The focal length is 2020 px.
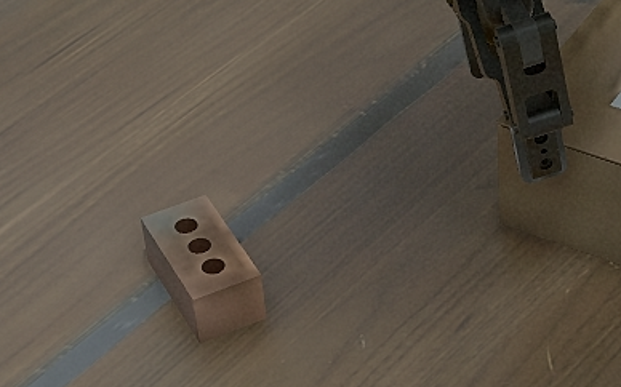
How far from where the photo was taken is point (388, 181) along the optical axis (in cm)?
104.7

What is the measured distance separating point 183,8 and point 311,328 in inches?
11.21

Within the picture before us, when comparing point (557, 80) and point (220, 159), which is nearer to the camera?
point (557, 80)

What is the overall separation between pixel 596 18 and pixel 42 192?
30.2cm

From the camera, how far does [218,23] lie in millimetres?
1167

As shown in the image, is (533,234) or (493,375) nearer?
(493,375)

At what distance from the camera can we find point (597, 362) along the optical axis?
0.937 metres

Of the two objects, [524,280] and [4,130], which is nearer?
[524,280]

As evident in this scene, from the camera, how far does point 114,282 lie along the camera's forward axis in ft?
3.293

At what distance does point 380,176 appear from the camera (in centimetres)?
105.1

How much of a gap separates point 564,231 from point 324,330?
0.425ft

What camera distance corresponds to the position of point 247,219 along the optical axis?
3.386 feet

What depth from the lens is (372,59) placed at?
1129mm

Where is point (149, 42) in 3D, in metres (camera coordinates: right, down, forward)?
(-0.092, -0.087, 1.158)

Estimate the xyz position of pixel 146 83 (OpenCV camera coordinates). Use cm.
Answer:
(-9.2, -6.1, 112.8)

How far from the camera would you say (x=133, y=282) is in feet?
3.289

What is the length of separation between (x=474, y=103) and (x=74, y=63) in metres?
0.232
